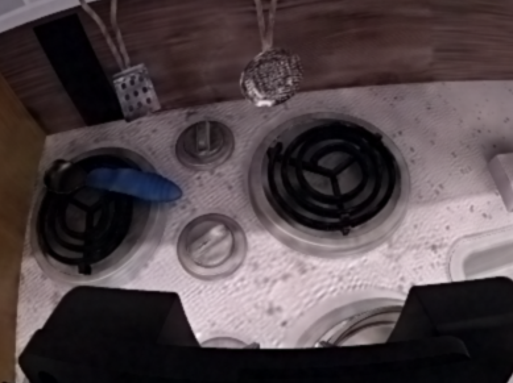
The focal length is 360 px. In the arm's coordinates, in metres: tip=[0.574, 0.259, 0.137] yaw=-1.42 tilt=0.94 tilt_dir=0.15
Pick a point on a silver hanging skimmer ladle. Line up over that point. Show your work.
Silver hanging skimmer ladle: at (244, 80)
Spot straight below the gripper: (288, 357)
Gap right in the image ≈ -0.027 m
Gap up in the image ≈ 0.171 m
Image right, in the arm's axes = (cos(yaw), sin(yaw)) = (cos(-1.42), sin(-1.42)) = (0.150, -0.989)
Image up, in the arm's axes = (-sin(yaw), cos(yaw)) = (0.989, 0.150)
Move = gap right × image right + gap up × image up = -0.027 × (0.150, -0.989) + 0.171 × (0.989, 0.150) = (0.165, 0.052) m
New position = tip + move = (0.574, 0.259) + (0.165, 0.052) = (0.739, 0.311) m
Length of the move = √(0.165² + 0.052²) = 0.173 m
Lined up already (within 0.02 m)? 0.173 ≥ 0.02, so no
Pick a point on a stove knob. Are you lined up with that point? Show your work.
Stove knob: at (207, 242)
Spot straight below the gripper: (288, 357)
Gap right in the image ≈ -0.055 m
Gap up in the image ≈ 0.077 m
Image right, in the arm's axes = (cos(yaw), sin(yaw)) = (cos(-1.42), sin(-1.42)) = (0.150, -0.989)
Image up, in the arm's axes = (-sin(yaw), cos(yaw)) = (0.989, 0.150)
Move = gap right × image right + gap up × image up = -0.055 × (0.150, -0.989) + 0.077 × (0.989, 0.150) = (0.068, 0.066) m
New position = tip + move = (0.574, 0.259) + (0.068, 0.066) = (0.642, 0.325) m
Length of the move = √(0.068² + 0.066²) = 0.095 m
Lined up (within 0.02 m)? 0.095 ≥ 0.02, so no
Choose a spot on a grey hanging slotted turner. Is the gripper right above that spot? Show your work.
Grey hanging slotted turner: at (149, 108)
Spot straight below the gripper: (288, 357)
Gap right in the image ≈ -0.103 m
Gap up in the image ≈ 0.171 m
Image right, in the arm's axes = (cos(yaw), sin(yaw)) = (cos(-1.42), sin(-1.42)) = (0.150, -0.989)
Image up, in the arm's axes = (-sin(yaw), cos(yaw)) = (0.989, 0.150)
Move = gap right × image right + gap up × image up = -0.103 × (0.150, -0.989) + 0.171 × (0.989, 0.150) = (0.154, 0.128) m
New position = tip + move = (0.574, 0.259) + (0.154, 0.128) = (0.728, 0.387) m
Length of the move = √(0.154² + 0.128²) = 0.200 m
Lined up (within 0.02 m)? 0.200 ≥ 0.02, so no
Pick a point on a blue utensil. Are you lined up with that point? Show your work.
Blue utensil: at (139, 182)
Spot straight below the gripper: (288, 357)
Gap right in the image ≈ -0.111 m
Gap up in the image ≈ 0.122 m
Image right, in the arm's axes = (cos(yaw), sin(yaw)) = (cos(-1.42), sin(-1.42)) = (0.150, -0.989)
Image up, in the arm's axes = (-sin(yaw), cos(yaw)) = (0.989, 0.150)
Move = gap right × image right + gap up × image up = -0.111 × (0.150, -0.989) + 0.122 × (0.989, 0.150) = (0.104, 0.128) m
New position = tip + move = (0.574, 0.259) + (0.104, 0.128) = (0.678, 0.387) m
Length of the move = √(0.104² + 0.128²) = 0.165 m
Lined up (within 0.02 m)? 0.165 ≥ 0.02, so no
